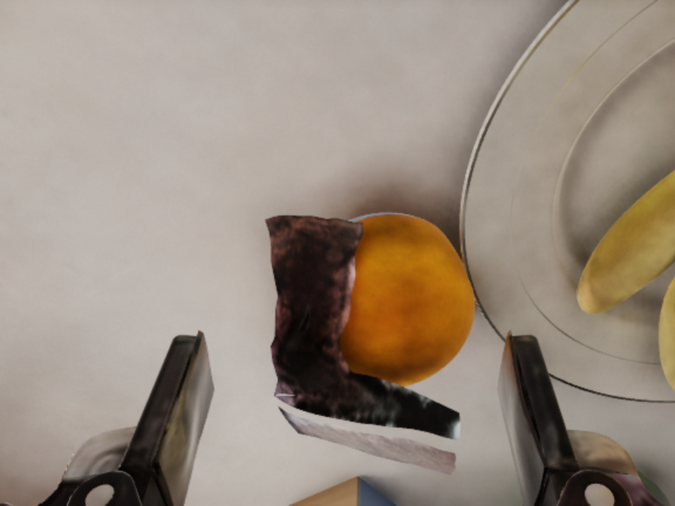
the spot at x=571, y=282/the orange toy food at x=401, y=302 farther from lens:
the spot at x=571, y=282
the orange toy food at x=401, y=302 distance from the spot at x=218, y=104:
0.074 m
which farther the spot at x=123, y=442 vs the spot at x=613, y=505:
the spot at x=123, y=442
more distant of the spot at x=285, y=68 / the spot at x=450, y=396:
the spot at x=450, y=396
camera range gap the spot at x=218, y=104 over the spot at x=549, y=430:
0.047 m
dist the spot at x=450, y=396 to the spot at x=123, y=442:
0.138 m
